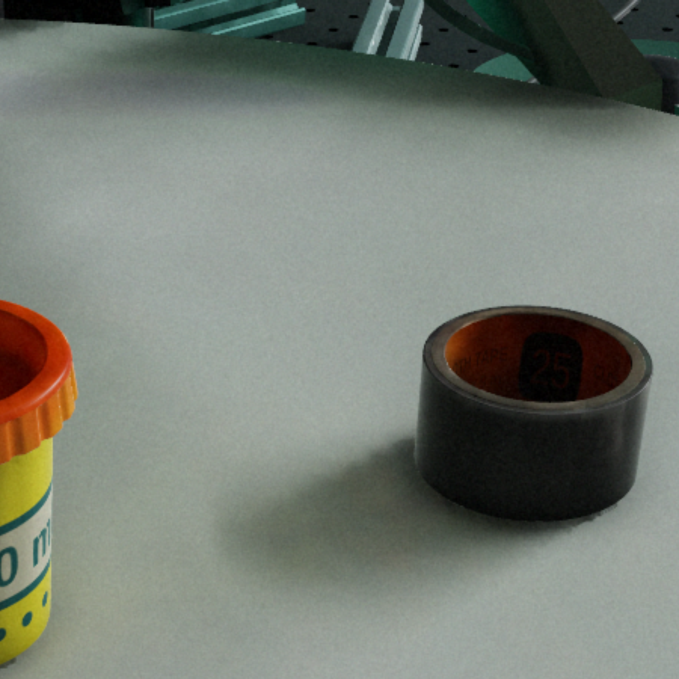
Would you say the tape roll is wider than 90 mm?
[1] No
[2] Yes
1
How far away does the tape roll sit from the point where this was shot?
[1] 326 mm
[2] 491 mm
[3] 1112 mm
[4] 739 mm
1
